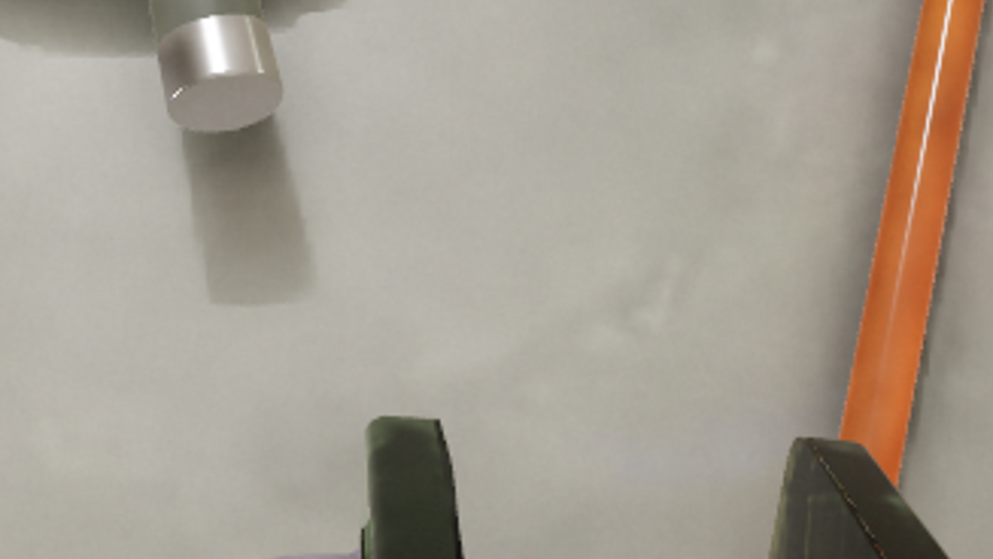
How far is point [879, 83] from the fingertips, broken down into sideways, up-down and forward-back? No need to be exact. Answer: 5 cm right, then 2 cm up, then 9 cm forward
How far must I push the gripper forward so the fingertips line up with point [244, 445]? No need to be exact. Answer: About 6 cm
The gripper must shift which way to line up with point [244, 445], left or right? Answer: Left
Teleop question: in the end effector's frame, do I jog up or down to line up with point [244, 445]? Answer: Down
